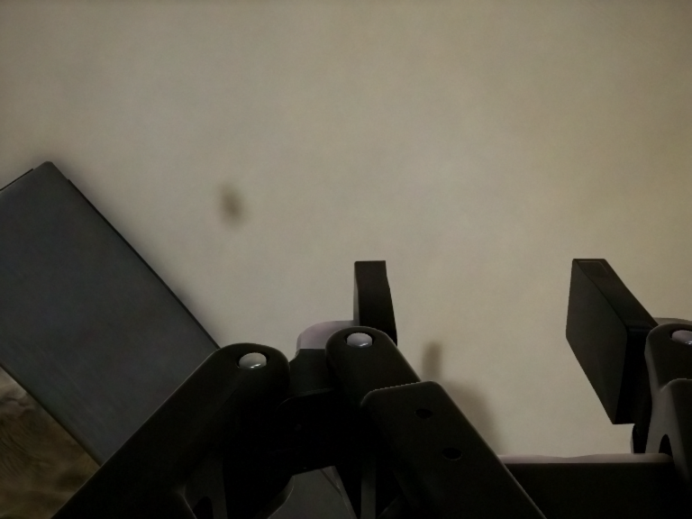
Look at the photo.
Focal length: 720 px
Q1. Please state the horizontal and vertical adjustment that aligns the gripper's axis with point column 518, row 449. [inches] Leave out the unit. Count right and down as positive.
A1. [+2.5, +6.7]

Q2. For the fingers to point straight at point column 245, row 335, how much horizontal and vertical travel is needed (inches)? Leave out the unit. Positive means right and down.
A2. [-3.2, +4.0]

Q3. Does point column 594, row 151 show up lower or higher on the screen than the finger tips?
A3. higher

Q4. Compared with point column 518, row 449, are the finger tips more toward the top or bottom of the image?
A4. top

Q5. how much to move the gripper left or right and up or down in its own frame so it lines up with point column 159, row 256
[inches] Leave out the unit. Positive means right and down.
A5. [-4.8, +2.3]

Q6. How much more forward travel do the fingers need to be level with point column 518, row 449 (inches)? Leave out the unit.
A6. 6.5

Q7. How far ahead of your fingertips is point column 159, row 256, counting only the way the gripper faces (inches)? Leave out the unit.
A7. 6.5

